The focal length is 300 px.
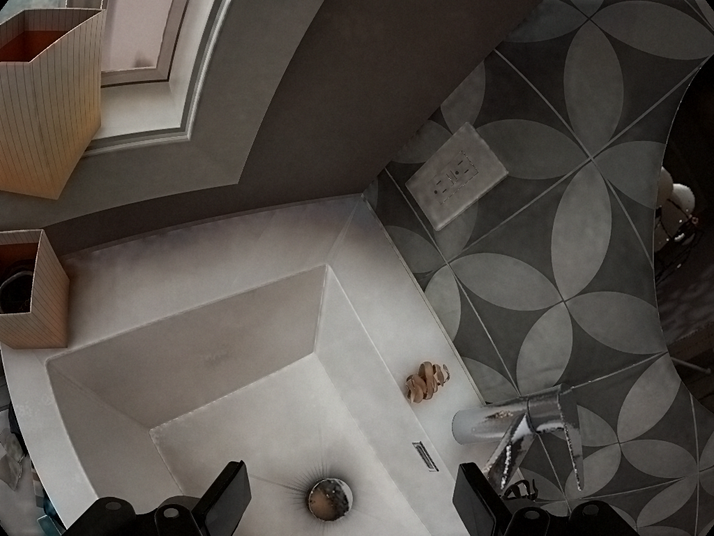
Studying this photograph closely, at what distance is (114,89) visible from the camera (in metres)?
0.163

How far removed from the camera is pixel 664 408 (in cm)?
19.6

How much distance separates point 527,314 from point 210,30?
40.4 centimetres

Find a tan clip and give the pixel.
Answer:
(422,387)

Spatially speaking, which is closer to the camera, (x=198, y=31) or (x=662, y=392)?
(x=198, y=31)

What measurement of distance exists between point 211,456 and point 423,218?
16.29 inches

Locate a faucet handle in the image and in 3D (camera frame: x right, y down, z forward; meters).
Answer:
(555, 400), at (0.201, 0.134, 0.241)

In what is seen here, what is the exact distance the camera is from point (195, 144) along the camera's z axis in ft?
0.653

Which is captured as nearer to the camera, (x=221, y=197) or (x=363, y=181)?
(x=221, y=197)

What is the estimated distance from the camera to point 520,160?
283mm

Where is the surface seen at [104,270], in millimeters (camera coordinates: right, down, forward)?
(-239, 2, 218)

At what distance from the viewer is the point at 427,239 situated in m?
0.401

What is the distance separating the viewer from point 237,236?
1.039 ft

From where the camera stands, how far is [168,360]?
0.837 feet

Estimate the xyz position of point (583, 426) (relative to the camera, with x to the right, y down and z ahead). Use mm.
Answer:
(298, 207, 281)

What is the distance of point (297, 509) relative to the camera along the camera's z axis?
30.8 cm

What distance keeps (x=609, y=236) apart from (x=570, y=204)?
0.180ft

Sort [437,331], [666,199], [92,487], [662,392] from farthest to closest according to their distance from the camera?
1. [437,331]
2. [662,392]
3. [666,199]
4. [92,487]

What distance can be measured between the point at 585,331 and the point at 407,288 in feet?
0.800
